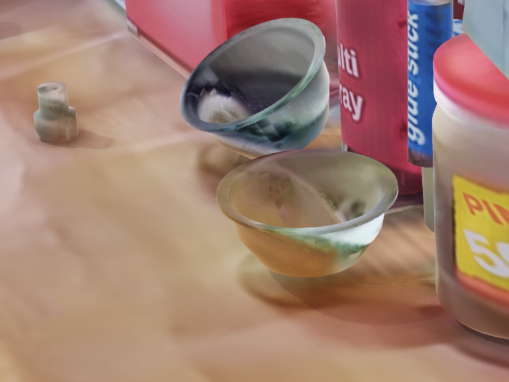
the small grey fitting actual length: 3.2 centimetres
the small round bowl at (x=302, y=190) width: 7.0 centimetres
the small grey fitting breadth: 2.2 centimetres
